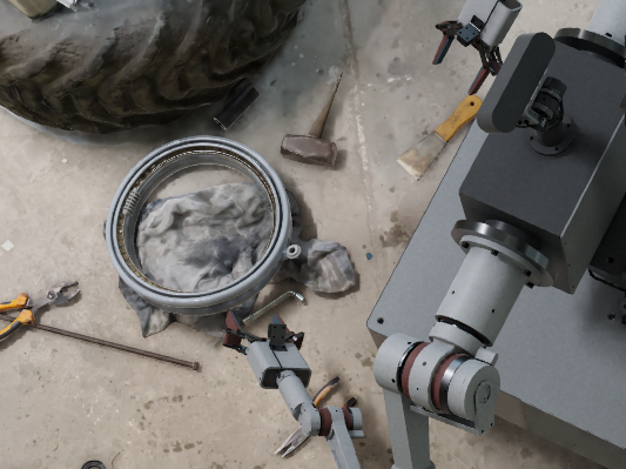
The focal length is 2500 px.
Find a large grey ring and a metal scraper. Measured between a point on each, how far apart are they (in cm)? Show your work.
Large grey ring: at (149, 173), depth ~ 455.5 cm
Metal scraper: at (436, 143), depth ~ 451.7 cm
Gap across the image ~ 52.1 cm
Depth gap = 455.5 - 451.7 = 3.8 cm
Distance = sqrt(gap across the image**2 + depth gap**2) = sqrt(52.1**2 + 3.8**2) = 52.2 cm
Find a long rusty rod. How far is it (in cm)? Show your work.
Position in the image: (98, 340)
Edge pixels: (23, 324), (198, 366)
Size in pixels = sqrt((198 - 23)**2 + (366 - 324)**2) = 180 px
Physical size ~ 33.8 cm
Distance from the camera = focal length * physical size / size in pixels = 2500 * 33.8 / 180 = 469.4 cm
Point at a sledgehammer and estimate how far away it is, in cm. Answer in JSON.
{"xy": [305, 145], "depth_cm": 452.4}
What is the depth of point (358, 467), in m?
3.97
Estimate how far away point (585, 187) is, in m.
3.56
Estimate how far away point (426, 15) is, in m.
4.61
